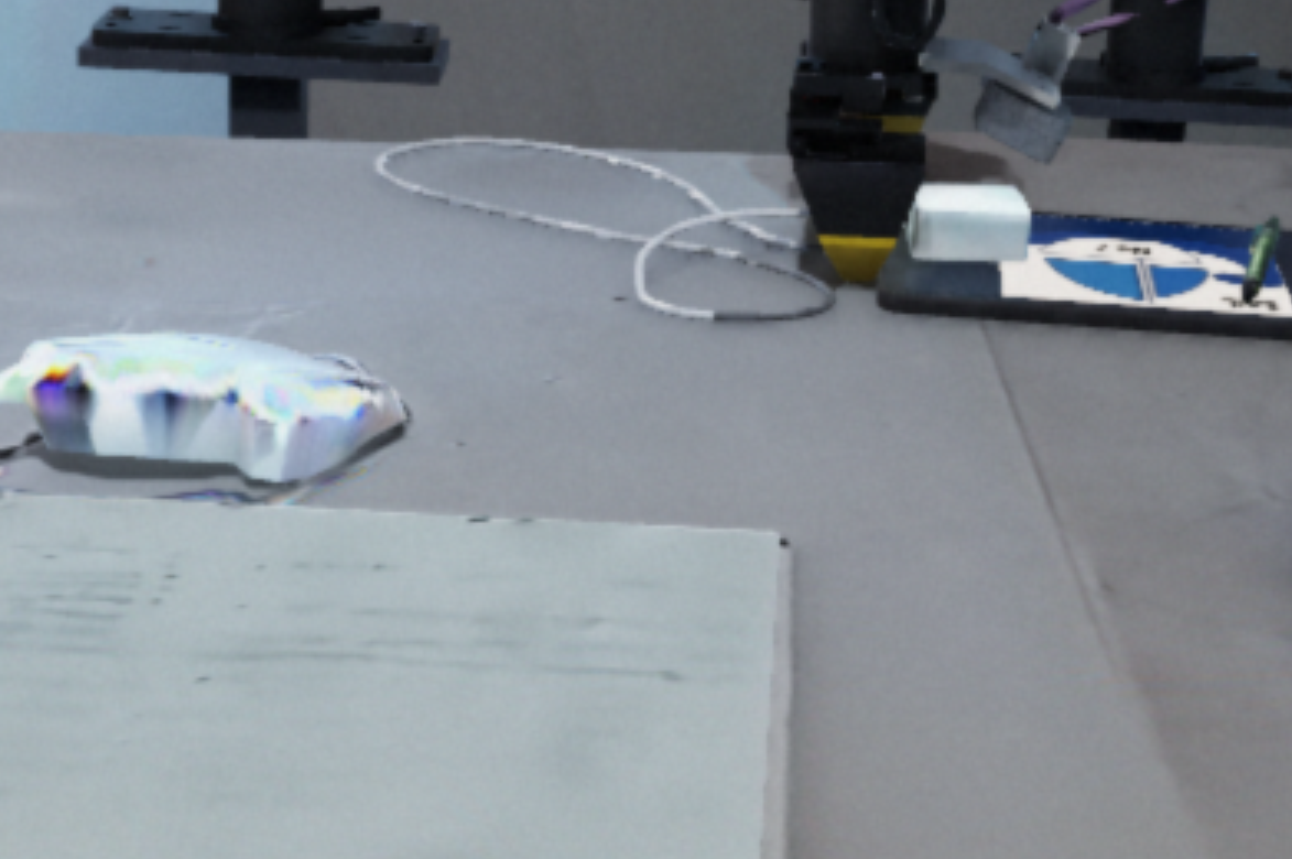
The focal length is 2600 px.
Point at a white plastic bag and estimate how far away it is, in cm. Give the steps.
Location: (332, 408)
Edge pixels: (120, 455), (135, 333)
Apparent size = sqrt((135 - 120)^2 + (455 - 333)^2) = 123 px
True size ≈ 4.6 cm
Distance from the camera = focal length * true size / apparent size = 2600 * 4.6 / 123 = 97.2 cm
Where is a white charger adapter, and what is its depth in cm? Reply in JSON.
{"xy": [996, 229], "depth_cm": 123.1}
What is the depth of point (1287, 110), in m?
1.644
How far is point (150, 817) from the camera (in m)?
0.689
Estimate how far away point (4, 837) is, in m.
0.674
